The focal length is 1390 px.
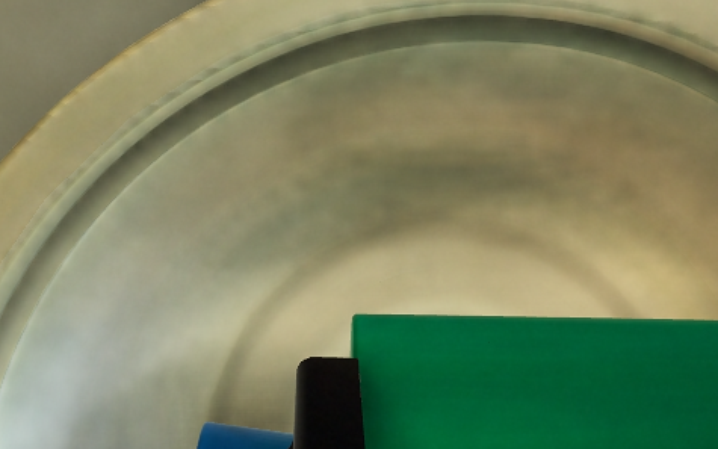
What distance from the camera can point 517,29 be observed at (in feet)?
0.580

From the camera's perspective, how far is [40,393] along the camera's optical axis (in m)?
0.191

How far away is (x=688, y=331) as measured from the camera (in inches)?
6.57

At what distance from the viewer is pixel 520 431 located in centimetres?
15.8

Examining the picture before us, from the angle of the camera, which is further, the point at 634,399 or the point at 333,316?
the point at 333,316

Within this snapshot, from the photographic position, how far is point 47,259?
0.579 ft

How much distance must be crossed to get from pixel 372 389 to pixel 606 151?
0.070m

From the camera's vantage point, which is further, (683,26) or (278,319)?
(278,319)

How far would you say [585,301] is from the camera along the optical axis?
225 mm

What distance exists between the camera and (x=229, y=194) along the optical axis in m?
0.208

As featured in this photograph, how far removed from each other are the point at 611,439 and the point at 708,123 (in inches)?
2.00

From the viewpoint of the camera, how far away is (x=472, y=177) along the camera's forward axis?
22.2 centimetres

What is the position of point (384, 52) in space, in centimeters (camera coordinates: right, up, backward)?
(0.3, 2.2, -17.7)

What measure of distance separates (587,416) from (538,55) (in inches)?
1.96

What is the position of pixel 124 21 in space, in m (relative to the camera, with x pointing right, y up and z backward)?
(-0.038, 0.033, -0.225)

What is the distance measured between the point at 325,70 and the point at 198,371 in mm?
66

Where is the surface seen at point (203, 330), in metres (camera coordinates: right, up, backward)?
(-0.025, -0.017, -0.222)

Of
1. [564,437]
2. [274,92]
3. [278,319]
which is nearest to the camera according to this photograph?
[564,437]

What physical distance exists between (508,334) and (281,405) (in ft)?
0.224

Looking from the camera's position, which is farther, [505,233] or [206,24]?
[505,233]

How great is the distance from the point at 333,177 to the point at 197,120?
0.046 m

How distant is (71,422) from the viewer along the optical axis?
203 millimetres

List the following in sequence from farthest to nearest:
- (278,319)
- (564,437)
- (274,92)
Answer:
(278,319), (274,92), (564,437)
